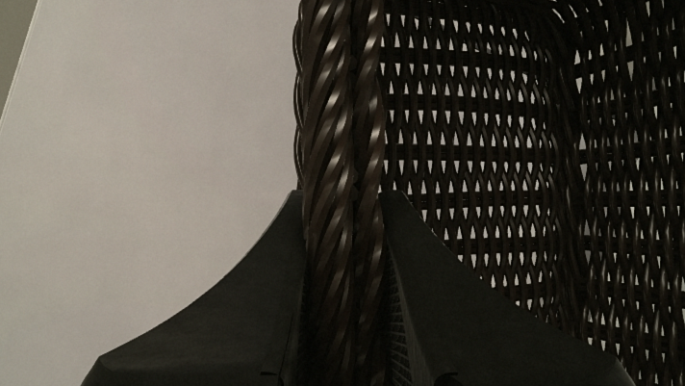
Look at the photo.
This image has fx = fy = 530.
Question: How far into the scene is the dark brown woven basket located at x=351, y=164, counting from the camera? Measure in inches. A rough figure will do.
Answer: 4 inches

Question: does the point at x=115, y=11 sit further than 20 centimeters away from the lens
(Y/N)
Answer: Y

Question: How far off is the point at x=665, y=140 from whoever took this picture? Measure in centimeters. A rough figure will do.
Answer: 22 centimeters

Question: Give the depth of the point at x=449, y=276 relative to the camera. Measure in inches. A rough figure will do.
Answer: 3 inches

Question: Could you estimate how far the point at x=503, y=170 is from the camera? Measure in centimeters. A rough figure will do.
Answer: 24 centimeters

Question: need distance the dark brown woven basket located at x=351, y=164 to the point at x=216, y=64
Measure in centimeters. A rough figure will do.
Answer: 31 centimeters

